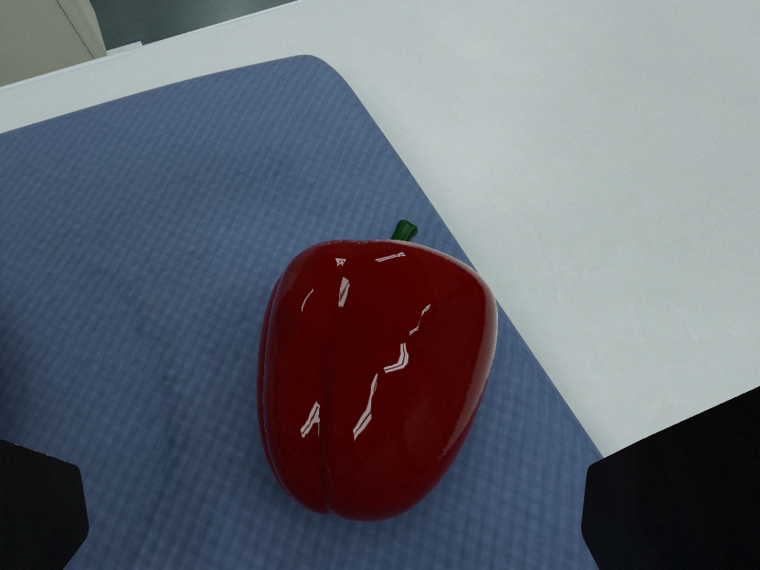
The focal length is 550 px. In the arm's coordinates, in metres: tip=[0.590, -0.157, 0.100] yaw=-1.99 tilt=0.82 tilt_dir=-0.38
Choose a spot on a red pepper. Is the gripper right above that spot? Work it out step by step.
Red pepper: at (338, 388)
Going straight down, the gripper lands: below the picture
Error right in the picture ≈ -0.008 m
Error up in the picture ≈ 0.042 m
Picture right, in the arm's axes = (cos(yaw), sin(yaw)) = (cos(-1.99), sin(-1.99)) = (-0.407, -0.913)
Picture up, in the arm's axes = (-sin(yaw), cos(yaw)) = (0.913, -0.407)
Move = error right × picture right + error up × picture up = -0.008 × (-0.407, -0.913) + 0.042 × (0.913, -0.407) = (0.042, -0.010) m
New position = tip + move = (0.590, -0.157) + (0.042, -0.010) = (0.632, -0.167) m
Distance to move = √(0.042² + (-0.010)²) = 0.043 m
Lined up (within 0.02 m)? 0.043 ≥ 0.02, so no
